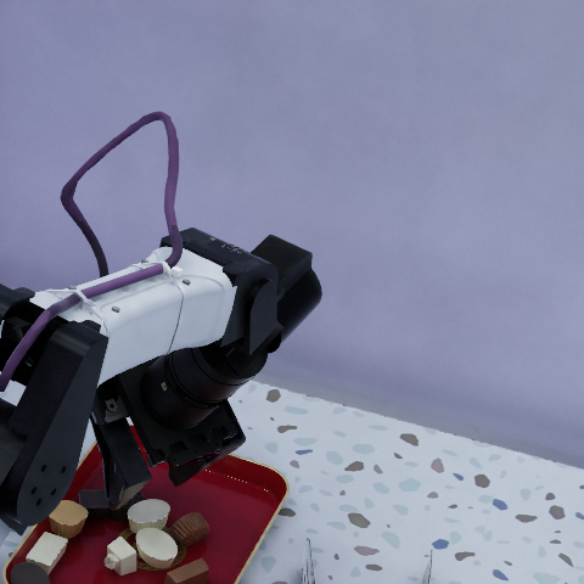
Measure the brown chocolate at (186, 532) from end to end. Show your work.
Physical size ≈ 2.8 cm
Opposite edges: (178, 541), (202, 517)
Size in the image = sqrt((202 - 178)^2 + (541 - 517)^2) = 34 px
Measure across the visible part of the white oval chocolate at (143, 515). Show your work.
Physical size ≈ 3.3 cm
Opposite edges: (128, 519), (168, 511)
Size in the image = sqrt((168 - 128)^2 + (519 - 511)^2) = 41 px
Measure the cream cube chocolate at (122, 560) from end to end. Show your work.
Physical size ≈ 2.9 cm
Opposite edges: (108, 546), (133, 571)
Size in the image = sqrt((133 - 108)^2 + (571 - 546)^2) = 35 px
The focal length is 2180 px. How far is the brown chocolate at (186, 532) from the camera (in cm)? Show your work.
Distance = focal length * physical size / size in the image = 2180 * 2.8 / 34 = 179.5 cm
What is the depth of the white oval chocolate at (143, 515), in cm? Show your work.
Distance = focal length * physical size / size in the image = 2180 * 3.3 / 41 = 175.5 cm
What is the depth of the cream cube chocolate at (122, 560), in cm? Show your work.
Distance = focal length * physical size / size in the image = 2180 * 2.9 / 35 = 180.6 cm
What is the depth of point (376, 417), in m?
1.93
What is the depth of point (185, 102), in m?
1.85
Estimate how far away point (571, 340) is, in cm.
188.7
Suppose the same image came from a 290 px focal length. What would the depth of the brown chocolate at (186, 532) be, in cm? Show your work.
Distance = focal length * physical size / size in the image = 290 * 2.8 / 34 = 23.9 cm
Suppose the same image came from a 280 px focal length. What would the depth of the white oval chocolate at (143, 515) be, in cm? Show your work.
Distance = focal length * physical size / size in the image = 280 * 3.3 / 41 = 22.5 cm
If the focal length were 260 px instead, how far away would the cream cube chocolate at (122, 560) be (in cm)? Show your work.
Distance = focal length * physical size / size in the image = 260 * 2.9 / 35 = 21.5 cm
